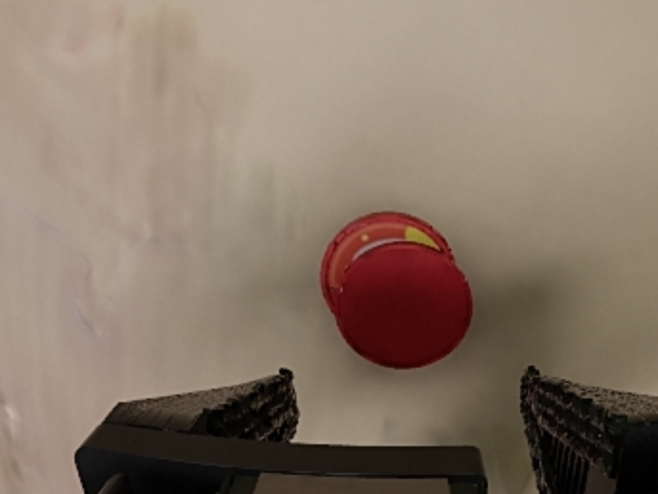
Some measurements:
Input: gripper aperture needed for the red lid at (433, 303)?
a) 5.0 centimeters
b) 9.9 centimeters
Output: a
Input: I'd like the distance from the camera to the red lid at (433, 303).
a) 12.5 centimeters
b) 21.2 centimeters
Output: b
